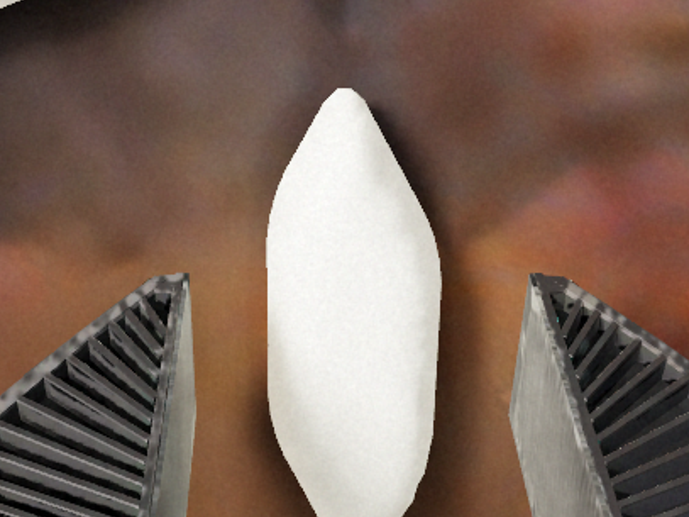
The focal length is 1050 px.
From where the picture was taken, pixel (327, 429) is about 15.3 cm away.
Pixel (386, 331) appears at a camera distance of 14.8 cm.
Looking through the camera, pixel (188, 443) is about 14.2 cm away.
Seen from the camera, pixel (66, 46) lies at a depth of 14.9 cm.
Pixel (188, 443) and pixel (589, 17) are 8.2 cm apart.
The scene depth at pixel (99, 31) is 14.8 cm.
